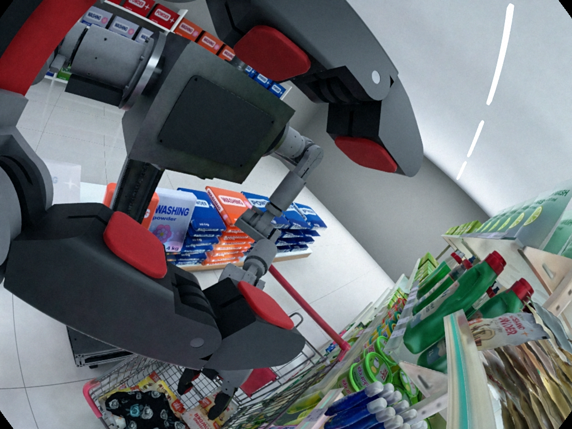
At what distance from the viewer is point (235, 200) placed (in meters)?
1.860

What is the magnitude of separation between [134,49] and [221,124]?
0.768 ft

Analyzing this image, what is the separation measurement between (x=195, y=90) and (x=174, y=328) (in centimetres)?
40.6

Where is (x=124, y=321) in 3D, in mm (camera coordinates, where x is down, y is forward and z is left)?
(37, 63, 55)

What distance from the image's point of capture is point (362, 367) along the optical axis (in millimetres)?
537

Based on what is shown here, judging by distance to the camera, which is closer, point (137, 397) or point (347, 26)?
point (347, 26)

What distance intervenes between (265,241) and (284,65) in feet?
2.175

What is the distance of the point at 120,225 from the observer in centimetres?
7.4

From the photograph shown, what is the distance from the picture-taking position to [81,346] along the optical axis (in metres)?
0.544

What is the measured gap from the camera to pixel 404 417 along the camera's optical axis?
1.037 ft

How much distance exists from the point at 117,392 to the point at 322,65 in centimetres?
85.5

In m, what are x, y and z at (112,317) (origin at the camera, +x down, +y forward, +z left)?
(0.035, 0.061, 0.059)

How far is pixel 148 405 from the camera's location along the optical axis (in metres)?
0.470

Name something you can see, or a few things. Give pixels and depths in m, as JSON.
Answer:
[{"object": "green jug", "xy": [428, 319], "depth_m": 0.475}, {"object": "shopping cart", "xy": [254, 384], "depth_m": 0.719}]

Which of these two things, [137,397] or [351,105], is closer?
[351,105]

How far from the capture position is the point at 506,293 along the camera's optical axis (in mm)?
348

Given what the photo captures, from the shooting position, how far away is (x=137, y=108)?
0.383 m

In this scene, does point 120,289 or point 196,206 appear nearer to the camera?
point 120,289
